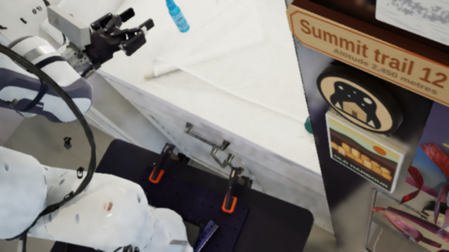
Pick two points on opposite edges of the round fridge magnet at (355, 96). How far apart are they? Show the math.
Physical size ≈ 5.7 cm
Endpoints: (320, 73), (399, 125)
Apparent size = √((399 - 320)² + (125 - 73)²) = 95 px
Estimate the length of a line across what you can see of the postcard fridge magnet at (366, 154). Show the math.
Physical size ≈ 6.4 cm
Endpoints: (327, 134), (399, 172)
Apparent size = √((399 - 327)² + (172 - 134)²) = 81 px
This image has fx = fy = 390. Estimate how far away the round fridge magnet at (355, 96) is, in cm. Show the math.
Depth = focal length · physical size / apparent size = 390 · 5.7 / 95 = 23.4 cm
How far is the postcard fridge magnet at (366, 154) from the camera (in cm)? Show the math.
Depth = focal length · physical size / apparent size = 390 · 6.4 / 81 = 30.8 cm
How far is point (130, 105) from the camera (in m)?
1.435
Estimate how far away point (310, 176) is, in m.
0.917
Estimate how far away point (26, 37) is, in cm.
70.9
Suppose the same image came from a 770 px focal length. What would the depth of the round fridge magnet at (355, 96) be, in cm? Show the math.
Depth = focal length · physical size / apparent size = 770 · 5.7 / 95 = 46.2 cm
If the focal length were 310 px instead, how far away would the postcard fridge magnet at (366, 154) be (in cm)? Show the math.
Depth = focal length · physical size / apparent size = 310 · 6.4 / 81 = 24.5 cm
